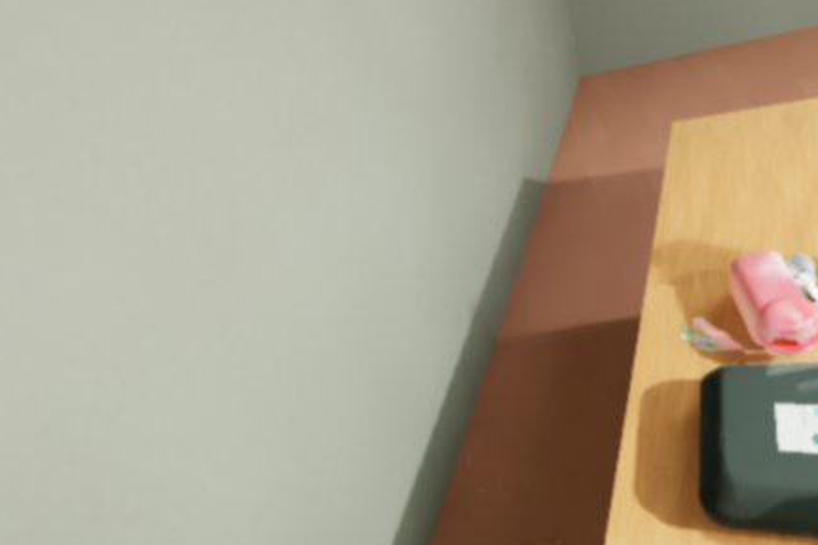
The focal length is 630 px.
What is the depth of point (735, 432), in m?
1.375
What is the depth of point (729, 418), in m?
1.400
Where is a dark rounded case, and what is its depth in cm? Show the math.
Location: (771, 464)
Edges: (795, 362), (795, 536)
Size in the image = 536 - 362 = 174 px
Physical size ≈ 38.7 cm
Distance from the camera = focal length * physical size / size in the image = 630 * 38.7 / 174 = 140.1 cm
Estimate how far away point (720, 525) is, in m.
1.369
